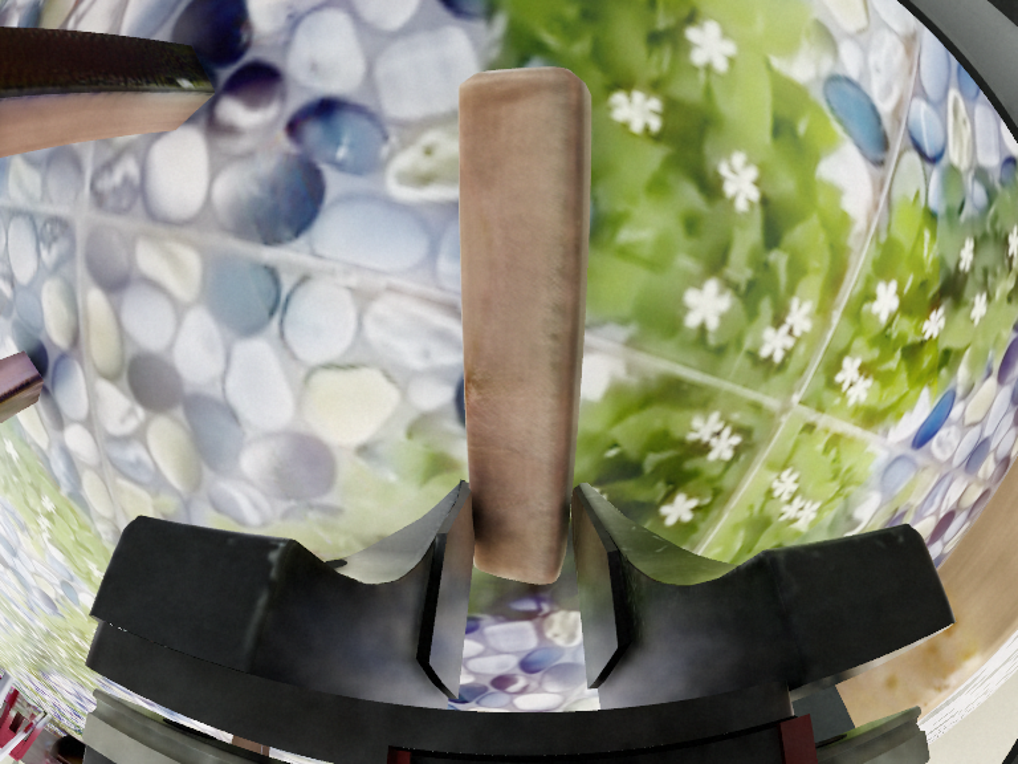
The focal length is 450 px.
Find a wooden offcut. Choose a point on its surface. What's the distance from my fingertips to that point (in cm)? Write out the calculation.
Where the fingertips would meet: at (522, 480), depth: about 13.9 cm
Wooden offcut: at (510, 239), depth: about 9.8 cm
Ahead = object depth - fingertip depth = 9.8 - 13.9 = -4.1 cm
Right of the fingertips: about -0.4 cm
Down from the fingertips: about -6.3 cm
Distance = sqrt(ahead^2 + right^2 + down^2) = sqrt((-4.1)^2 + (-0.4)^2 + (-6.3)^2) = 7.5 cm
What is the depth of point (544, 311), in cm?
10.2
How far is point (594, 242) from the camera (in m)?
0.174
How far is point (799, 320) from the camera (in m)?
0.190
